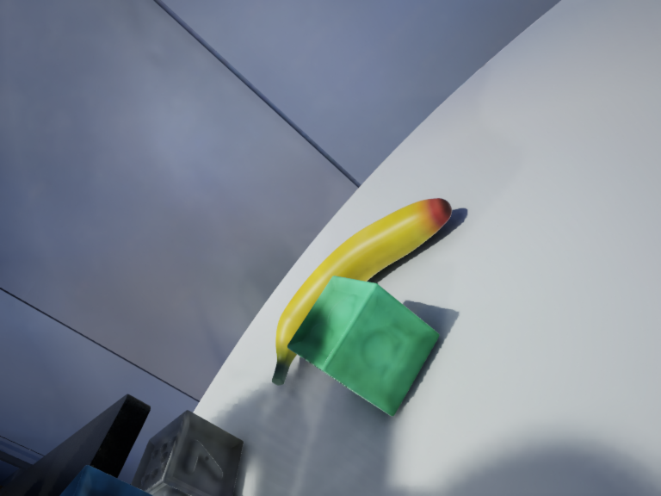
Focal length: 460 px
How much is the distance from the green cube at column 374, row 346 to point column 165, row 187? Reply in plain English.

That's roughly 1109 mm.

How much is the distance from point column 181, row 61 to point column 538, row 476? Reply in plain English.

That's roughly 1052 mm.

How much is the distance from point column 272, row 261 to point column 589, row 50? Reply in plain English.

That's roughly 1093 mm.

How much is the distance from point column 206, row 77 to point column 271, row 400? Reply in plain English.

That's roughly 856 mm.

